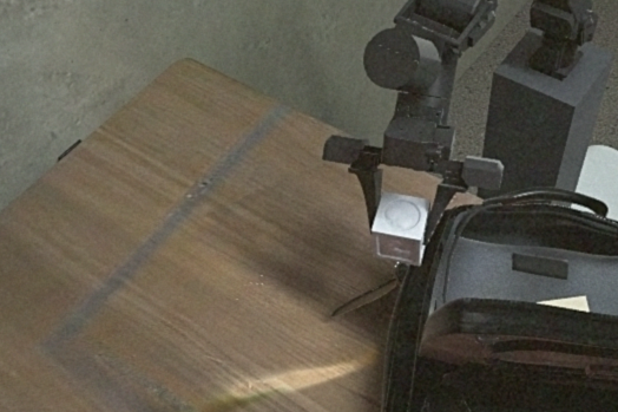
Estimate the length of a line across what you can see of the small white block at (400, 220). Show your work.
Actual size ~ 7.2 cm
Edges: (394, 260), (405, 196)
Size in the image = sqrt((405 - 394)**2 + (260 - 196)**2) = 65 px
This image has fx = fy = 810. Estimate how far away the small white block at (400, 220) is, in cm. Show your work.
Depth = focal length * actual size / size in the image = 810 * 7.2 / 65 = 89.7 cm
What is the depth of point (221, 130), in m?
1.218
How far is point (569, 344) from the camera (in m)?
0.619
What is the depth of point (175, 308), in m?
1.030
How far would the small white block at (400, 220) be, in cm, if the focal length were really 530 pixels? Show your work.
Depth = focal length * actual size / size in the image = 530 * 7.2 / 65 = 58.7 cm
